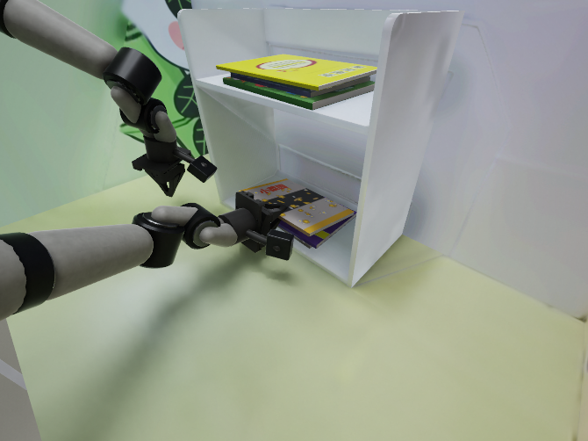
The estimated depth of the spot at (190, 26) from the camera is 478 mm.
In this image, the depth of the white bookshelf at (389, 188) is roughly 411 mm.
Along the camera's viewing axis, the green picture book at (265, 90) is 413 mm out.
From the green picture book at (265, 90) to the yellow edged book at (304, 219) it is 236 mm.
